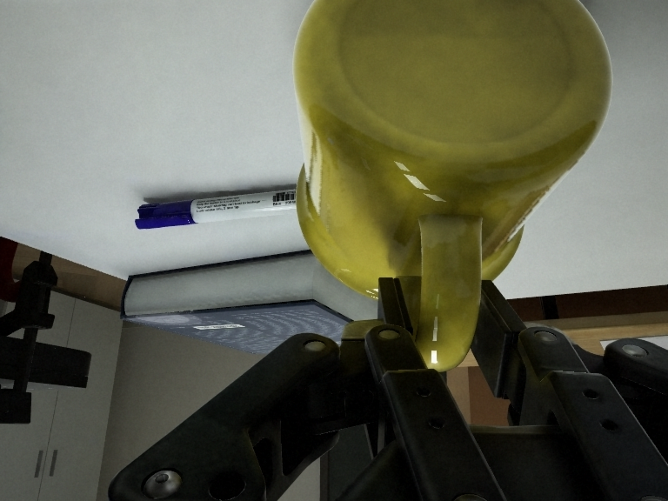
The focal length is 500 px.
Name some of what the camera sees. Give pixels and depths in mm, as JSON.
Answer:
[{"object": "white marker", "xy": [283, 197], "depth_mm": 301}]

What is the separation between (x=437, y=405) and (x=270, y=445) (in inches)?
1.39

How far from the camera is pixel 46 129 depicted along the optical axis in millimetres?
251

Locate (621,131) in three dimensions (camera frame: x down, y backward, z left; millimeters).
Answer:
(-60, -250, -145)

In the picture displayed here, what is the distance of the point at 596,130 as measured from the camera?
12.6 centimetres

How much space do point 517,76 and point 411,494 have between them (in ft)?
0.35

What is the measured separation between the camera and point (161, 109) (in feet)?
0.77

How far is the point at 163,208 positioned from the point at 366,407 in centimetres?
23.8

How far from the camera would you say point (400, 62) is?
0.437ft

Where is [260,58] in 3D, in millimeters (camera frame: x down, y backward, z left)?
(-79, -203, 30)

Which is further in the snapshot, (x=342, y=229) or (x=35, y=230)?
(x=35, y=230)

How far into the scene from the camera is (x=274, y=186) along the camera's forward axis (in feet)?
1.01

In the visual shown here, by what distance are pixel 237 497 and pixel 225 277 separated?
1.220 feet

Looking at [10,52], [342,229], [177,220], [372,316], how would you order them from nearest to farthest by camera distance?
[342,229]
[10,52]
[177,220]
[372,316]

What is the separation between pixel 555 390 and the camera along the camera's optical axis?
0.312 ft

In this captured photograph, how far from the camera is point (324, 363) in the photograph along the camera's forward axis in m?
0.11

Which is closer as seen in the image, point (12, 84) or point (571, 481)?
point (571, 481)

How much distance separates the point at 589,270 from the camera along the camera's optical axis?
0.46 metres
